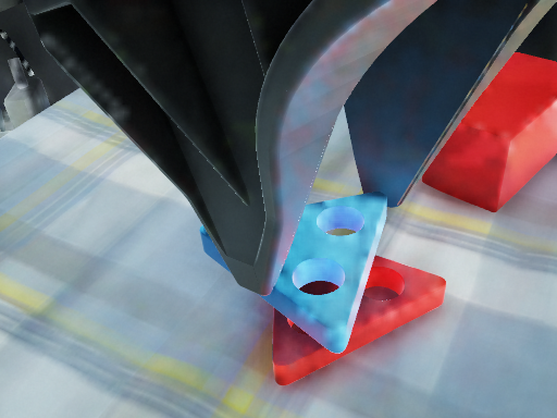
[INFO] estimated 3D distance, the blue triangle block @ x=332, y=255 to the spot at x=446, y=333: 4 centimetres.
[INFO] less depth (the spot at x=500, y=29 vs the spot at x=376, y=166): The spot at x=500, y=29.
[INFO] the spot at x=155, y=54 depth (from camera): 10 centimetres.
